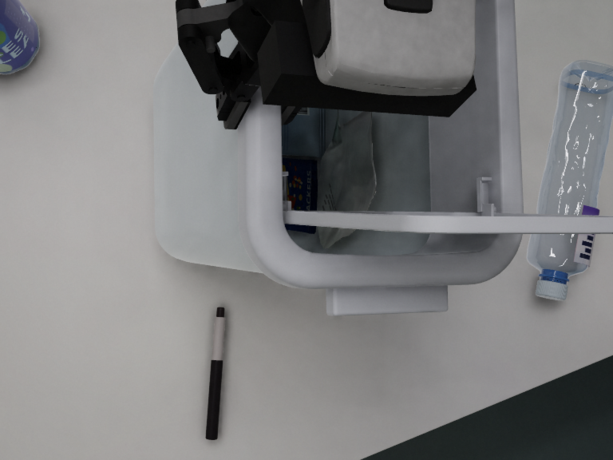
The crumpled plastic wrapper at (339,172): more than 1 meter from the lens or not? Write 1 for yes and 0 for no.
0
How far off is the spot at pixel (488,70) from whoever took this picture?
The camera is 0.581 meters from the spot at pixel (488,70).
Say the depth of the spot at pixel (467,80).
Looks like 0.351 meters.
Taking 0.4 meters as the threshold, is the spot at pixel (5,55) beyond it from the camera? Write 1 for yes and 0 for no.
1
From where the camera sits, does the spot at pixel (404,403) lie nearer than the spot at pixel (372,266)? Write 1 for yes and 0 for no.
0
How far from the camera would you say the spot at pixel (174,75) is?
0.726 meters from the camera.
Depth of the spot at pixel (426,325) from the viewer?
0.883 meters.
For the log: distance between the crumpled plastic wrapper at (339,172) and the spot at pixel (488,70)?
0.251 meters or so.
